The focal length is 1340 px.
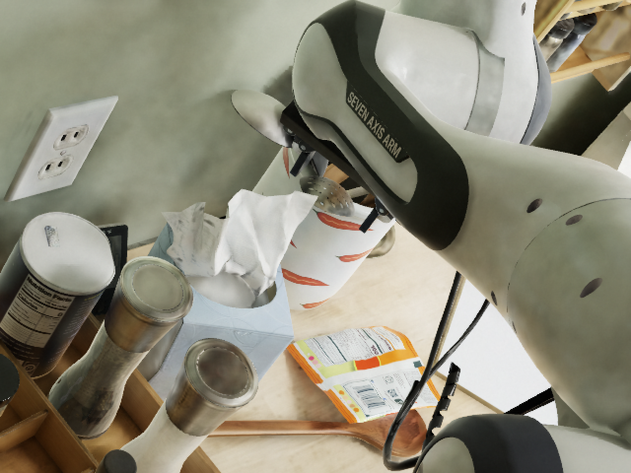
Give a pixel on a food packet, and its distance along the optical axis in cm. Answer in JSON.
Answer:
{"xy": [364, 360], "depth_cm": 139.3}

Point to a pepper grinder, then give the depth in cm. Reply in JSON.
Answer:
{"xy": [80, 388], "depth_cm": 116.2}

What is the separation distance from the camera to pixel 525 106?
93.8 cm

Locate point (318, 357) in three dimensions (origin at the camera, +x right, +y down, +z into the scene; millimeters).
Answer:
(4, 124, 1378)

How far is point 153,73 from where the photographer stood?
112.9 centimetres

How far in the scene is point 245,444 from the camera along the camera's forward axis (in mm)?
1290

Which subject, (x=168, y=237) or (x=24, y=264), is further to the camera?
(x=168, y=237)

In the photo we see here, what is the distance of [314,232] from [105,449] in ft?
0.99

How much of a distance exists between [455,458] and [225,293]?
0.60 metres

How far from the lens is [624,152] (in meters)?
1.86

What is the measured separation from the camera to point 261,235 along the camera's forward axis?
3.945ft

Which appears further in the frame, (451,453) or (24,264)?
(24,264)

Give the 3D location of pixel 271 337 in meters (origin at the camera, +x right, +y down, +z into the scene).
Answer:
(-0.040, 0.091, 1.214)

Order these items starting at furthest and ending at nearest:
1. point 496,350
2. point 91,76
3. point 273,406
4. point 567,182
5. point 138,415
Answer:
point 496,350
point 273,406
point 138,415
point 91,76
point 567,182

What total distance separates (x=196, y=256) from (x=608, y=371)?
58.7cm

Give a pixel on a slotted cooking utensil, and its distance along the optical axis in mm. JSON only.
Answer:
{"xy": [335, 199], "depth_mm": 1219}

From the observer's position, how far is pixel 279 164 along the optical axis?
1353mm

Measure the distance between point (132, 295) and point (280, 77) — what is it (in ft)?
1.02

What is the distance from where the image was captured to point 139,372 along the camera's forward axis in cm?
121.6

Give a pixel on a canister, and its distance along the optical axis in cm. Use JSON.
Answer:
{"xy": [44, 279], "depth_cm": 110.5}

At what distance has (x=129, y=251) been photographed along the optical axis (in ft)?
4.51
